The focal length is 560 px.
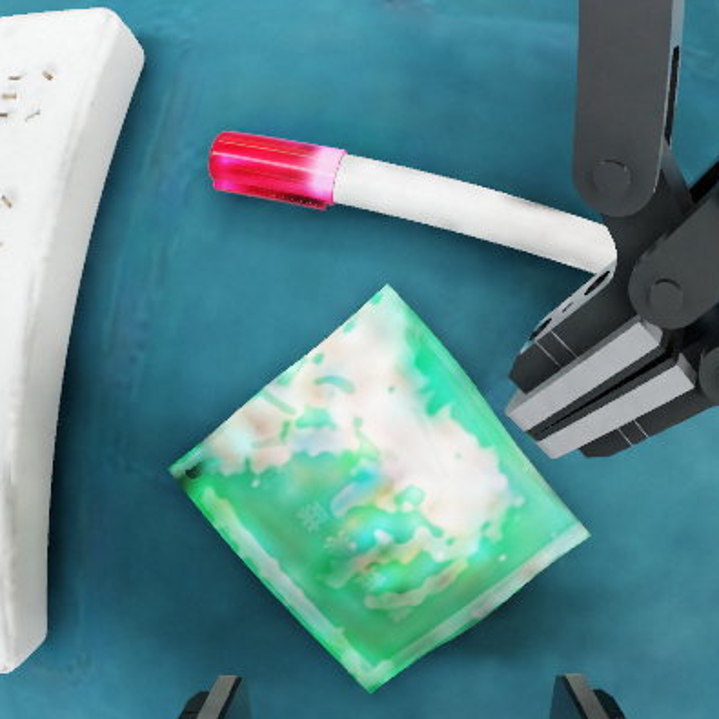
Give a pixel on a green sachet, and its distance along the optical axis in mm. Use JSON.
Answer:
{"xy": [372, 459], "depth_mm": 158}

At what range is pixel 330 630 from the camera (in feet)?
0.536

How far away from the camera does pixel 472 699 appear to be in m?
0.163

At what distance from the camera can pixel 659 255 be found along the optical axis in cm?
7.1

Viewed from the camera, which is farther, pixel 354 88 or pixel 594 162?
pixel 354 88

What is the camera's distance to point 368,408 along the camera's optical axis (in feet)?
0.524

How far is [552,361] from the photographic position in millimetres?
98

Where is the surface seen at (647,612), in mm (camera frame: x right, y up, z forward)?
(97, -84, 159)

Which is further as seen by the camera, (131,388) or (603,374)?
(131,388)

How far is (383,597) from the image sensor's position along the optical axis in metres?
0.160

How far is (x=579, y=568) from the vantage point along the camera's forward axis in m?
0.160

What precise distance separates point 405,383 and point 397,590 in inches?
2.47

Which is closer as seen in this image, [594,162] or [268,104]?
[594,162]

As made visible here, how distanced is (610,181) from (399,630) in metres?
0.145

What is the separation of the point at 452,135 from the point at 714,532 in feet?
0.509

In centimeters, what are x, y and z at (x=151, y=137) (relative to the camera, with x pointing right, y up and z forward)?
(-6.9, 7.4, 16.9)

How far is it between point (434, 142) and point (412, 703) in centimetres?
18.2

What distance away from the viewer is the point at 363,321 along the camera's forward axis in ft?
0.531
